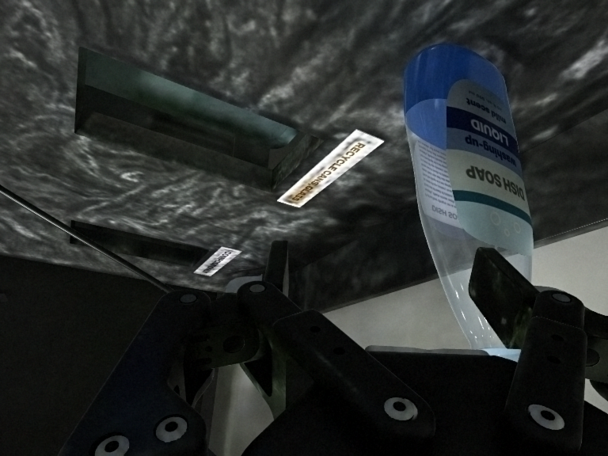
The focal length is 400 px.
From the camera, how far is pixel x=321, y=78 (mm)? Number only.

346

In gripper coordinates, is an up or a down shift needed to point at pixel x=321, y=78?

up

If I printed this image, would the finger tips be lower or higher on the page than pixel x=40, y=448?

higher

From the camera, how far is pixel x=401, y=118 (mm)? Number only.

388

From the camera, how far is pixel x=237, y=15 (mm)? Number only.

294

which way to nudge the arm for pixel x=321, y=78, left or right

left

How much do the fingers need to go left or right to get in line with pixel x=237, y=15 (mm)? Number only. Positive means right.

-81

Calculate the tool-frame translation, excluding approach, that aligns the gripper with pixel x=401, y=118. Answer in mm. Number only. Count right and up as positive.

[+60, +29]

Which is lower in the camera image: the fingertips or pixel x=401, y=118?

the fingertips

